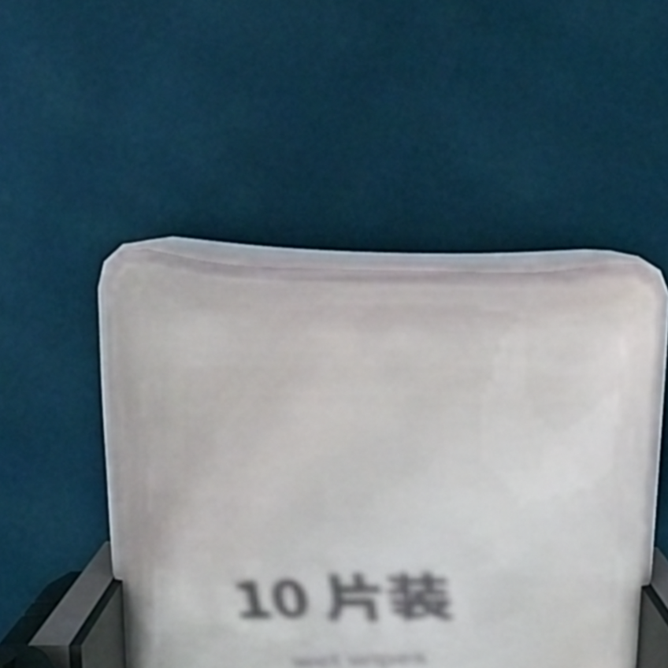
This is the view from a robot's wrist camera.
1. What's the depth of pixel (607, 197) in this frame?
15.2 centimetres
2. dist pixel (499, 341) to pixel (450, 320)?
0.7 centimetres
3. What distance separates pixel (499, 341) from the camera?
12.3 centimetres
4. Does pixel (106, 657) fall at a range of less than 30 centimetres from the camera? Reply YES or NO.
YES
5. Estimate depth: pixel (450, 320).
12.3 centimetres
